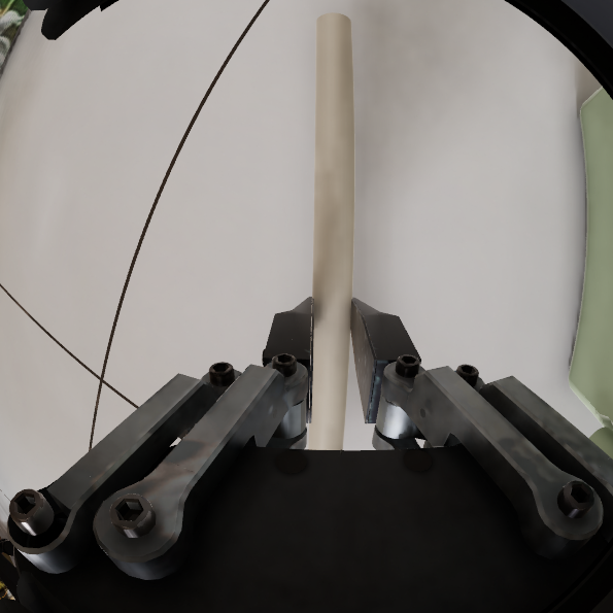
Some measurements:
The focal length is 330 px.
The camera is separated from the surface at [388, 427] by 2.8 inches.
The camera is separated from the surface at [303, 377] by 2.7 inches.
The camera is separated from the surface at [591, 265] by 5.5 inches.
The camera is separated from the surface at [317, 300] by 4.9 inches.
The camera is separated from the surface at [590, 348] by 5.4 inches.
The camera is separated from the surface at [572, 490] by 1.1 inches.
